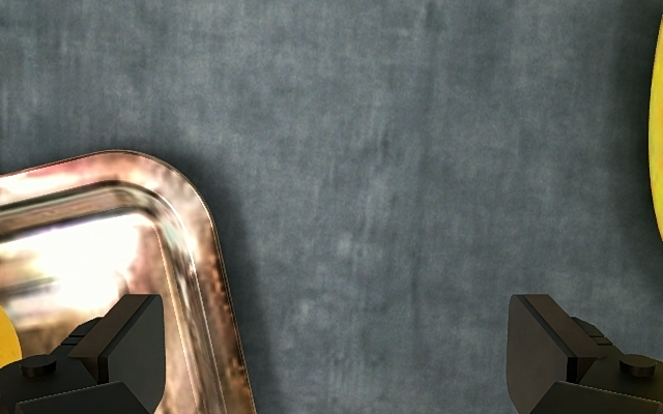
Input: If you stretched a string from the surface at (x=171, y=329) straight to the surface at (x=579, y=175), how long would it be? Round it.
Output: approx 0.16 metres
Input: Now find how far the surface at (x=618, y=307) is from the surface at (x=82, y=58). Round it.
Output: approx 0.21 metres
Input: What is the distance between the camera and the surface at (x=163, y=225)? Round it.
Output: I'd say 0.27 metres.
